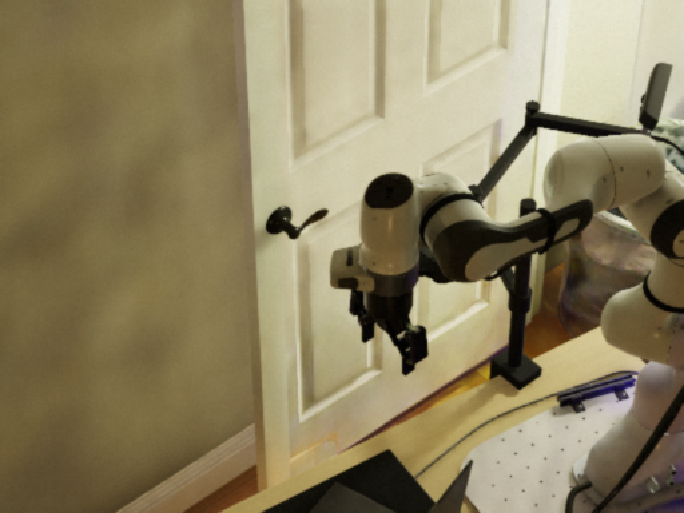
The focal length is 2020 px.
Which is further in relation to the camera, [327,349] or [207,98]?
[327,349]

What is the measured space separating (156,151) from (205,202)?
0.758ft

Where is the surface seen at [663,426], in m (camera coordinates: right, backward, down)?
(0.531, -3.336, 0.281)

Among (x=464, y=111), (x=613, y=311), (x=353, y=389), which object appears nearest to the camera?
(x=613, y=311)

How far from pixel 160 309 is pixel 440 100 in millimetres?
740

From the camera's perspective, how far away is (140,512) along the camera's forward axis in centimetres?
463.6

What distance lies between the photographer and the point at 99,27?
3.677 m

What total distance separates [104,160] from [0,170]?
0.820 feet

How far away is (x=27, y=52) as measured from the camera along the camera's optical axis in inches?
141.31

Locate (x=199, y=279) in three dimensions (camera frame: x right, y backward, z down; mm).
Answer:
(-304, -4312, 50)

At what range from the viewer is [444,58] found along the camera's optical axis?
422.2 centimetres

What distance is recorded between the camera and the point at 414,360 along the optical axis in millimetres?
3027

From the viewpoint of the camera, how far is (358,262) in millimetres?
2969

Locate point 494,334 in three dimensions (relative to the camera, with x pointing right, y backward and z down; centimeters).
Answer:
(38.1, -502.7, 19.5)

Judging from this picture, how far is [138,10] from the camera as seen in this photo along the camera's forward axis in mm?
3721

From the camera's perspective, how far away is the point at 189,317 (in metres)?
4.361

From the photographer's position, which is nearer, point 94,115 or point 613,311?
point 613,311

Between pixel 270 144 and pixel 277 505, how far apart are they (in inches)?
33.61

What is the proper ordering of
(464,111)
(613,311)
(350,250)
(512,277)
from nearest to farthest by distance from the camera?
1. (350,250)
2. (613,311)
3. (512,277)
4. (464,111)

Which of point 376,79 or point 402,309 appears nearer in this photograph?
point 402,309

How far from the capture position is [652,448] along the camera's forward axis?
3.347 metres

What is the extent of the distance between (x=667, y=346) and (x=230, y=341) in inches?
56.10

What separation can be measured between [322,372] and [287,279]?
374 millimetres
